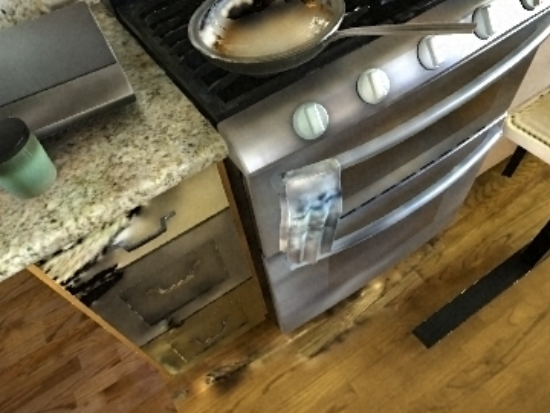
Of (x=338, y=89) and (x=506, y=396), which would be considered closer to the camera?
(x=338, y=89)

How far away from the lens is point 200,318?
1.00 metres

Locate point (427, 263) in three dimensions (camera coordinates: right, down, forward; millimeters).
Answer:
(555, 214, 1472)

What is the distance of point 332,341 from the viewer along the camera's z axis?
132.8 cm

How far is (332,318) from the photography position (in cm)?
137.6

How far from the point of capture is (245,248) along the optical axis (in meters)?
0.94

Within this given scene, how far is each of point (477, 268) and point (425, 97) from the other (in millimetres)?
912

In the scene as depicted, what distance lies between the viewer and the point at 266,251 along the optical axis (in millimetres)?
848

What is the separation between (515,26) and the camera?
77.8cm

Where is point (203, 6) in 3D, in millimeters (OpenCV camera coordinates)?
(-134, -368, 733)

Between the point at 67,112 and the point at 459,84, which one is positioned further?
the point at 459,84

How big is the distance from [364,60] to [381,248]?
25.68 inches

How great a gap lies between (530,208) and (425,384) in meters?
0.82

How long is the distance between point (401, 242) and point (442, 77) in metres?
0.62

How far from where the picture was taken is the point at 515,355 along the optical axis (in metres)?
1.26

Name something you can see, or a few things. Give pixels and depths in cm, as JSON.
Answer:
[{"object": "frying pan", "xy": [289, 61], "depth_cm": 62.2}, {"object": "lid", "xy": [265, 5], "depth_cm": 63.2}, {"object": "drawer", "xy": [139, 312], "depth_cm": 84.0}, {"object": "gray flat box", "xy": [0, 81], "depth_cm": 69.6}]

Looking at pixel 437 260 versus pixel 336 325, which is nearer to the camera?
pixel 336 325

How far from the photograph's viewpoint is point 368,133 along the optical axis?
0.75 metres
